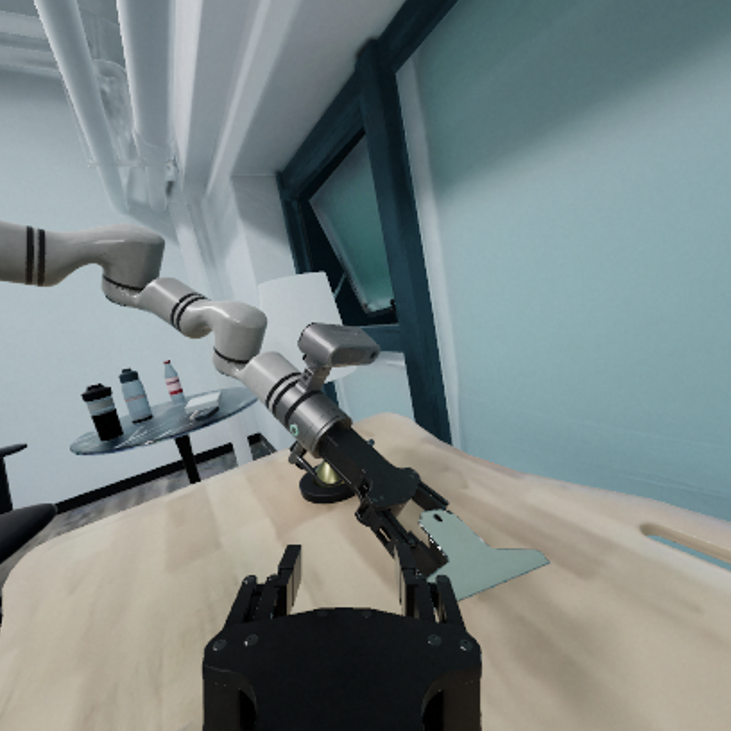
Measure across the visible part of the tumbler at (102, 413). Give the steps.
Physical size: about 23.2 cm
Edge pixels: (93, 383), (111, 438)
Size in pixels = sqrt((111 - 93)^2 + (438 - 383)^2) = 58 px
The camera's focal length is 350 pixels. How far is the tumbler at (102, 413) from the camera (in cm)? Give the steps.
Depth = focal length * physical size / size in pixels = 350 * 23.2 / 58 = 140.0 cm
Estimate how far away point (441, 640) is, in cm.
11.3
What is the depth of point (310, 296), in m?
0.528
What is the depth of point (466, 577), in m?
0.256
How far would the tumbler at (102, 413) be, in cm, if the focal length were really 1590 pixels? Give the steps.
Depth = focal length * physical size / size in pixels = 1590 * 23.2 / 58 = 636.0 cm
